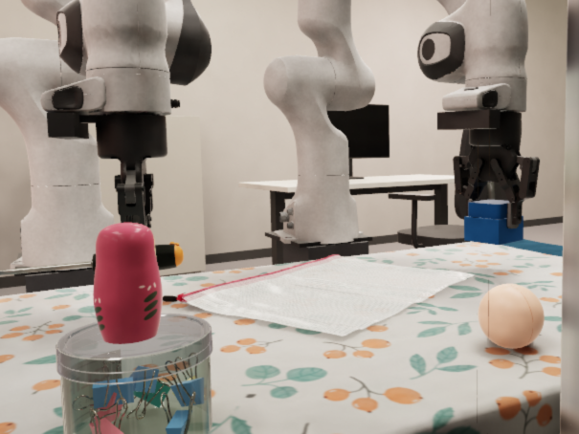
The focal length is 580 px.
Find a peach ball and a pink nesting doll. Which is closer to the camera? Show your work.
Peach ball: pixel (523, 326), depth ~ 52.2 cm
Pink nesting doll: pixel (140, 311), depth ~ 35.8 cm
Depths: 35.8 < 52.2
Closer: pink nesting doll
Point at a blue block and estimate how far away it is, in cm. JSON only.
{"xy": [487, 224], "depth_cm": 84.7}
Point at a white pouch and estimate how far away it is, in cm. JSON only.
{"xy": [290, 292], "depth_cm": 76.0}
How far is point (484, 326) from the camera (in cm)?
54.2
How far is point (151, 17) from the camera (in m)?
0.62
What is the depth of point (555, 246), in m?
1.12
